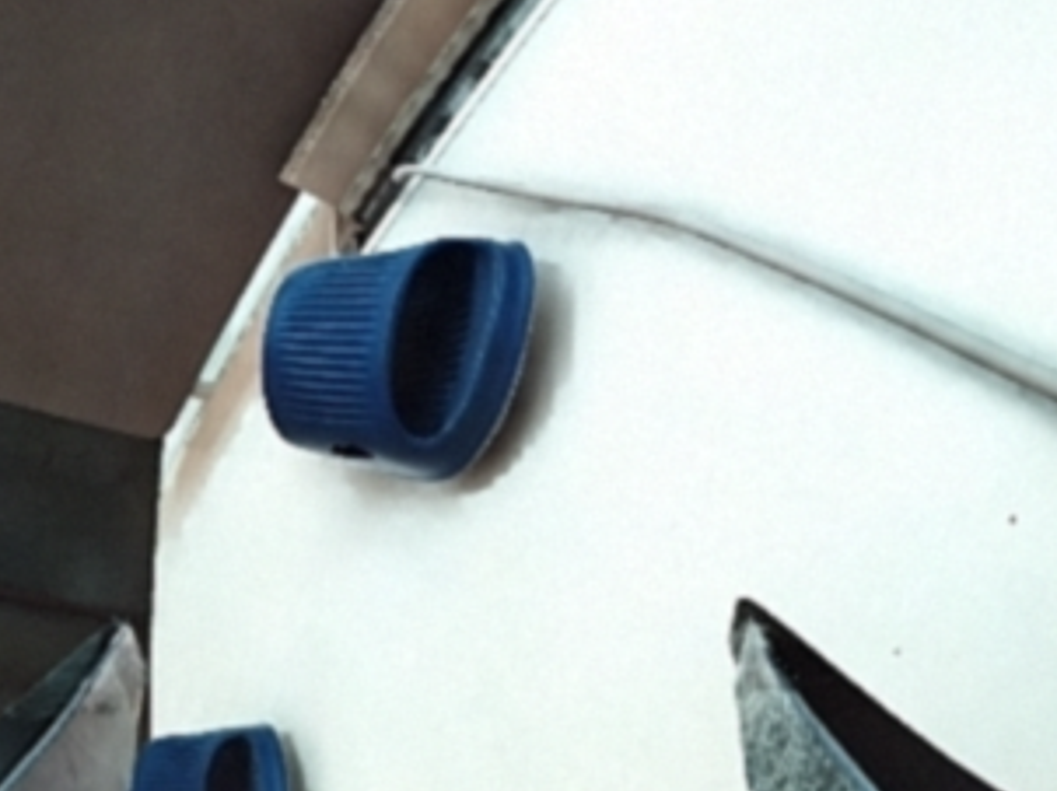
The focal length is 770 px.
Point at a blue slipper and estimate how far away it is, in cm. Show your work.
Pixel: (400, 344)
Endpoints: (399, 248), (399, 478)
Size in pixels = 478 - 248 = 230 px
True size ≈ 11.0 cm
Distance = focal length * true size / size in pixels = 770 * 11.0 / 230 = 36.8 cm
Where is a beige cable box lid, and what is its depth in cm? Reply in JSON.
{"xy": [372, 96], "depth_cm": 54.8}
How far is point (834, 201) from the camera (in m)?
0.219
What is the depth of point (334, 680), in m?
0.400
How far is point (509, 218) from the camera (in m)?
0.381
